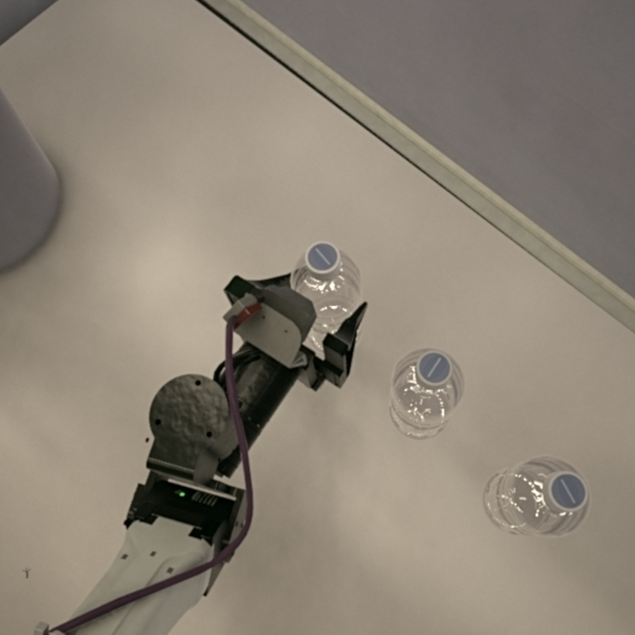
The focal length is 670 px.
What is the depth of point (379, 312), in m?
0.783
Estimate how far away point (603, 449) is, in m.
0.716
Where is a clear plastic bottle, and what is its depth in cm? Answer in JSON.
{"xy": [516, 491], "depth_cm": 54.9}
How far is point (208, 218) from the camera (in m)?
0.838
